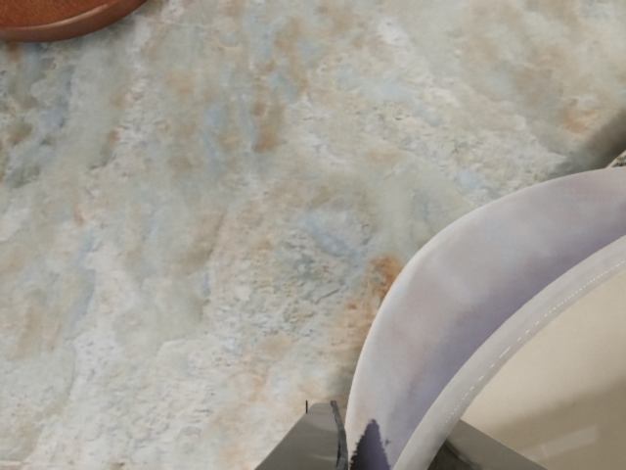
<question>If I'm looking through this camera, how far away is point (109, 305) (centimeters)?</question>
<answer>21.9</answer>
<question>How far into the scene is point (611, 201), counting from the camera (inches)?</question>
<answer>2.5</answer>
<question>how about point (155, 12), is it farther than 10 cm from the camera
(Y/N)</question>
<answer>Y.</answer>
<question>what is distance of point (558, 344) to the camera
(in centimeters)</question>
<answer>13.1</answer>
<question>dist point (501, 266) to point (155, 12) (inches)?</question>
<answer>7.5</answer>
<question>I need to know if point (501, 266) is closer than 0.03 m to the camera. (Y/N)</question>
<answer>N.</answer>
